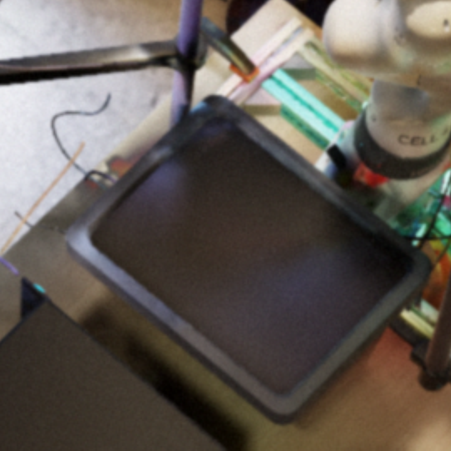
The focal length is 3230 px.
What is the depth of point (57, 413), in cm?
388.1
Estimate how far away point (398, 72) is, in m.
3.817
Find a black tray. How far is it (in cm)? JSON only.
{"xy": [289, 271], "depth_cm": 391.1}
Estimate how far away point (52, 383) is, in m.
3.899
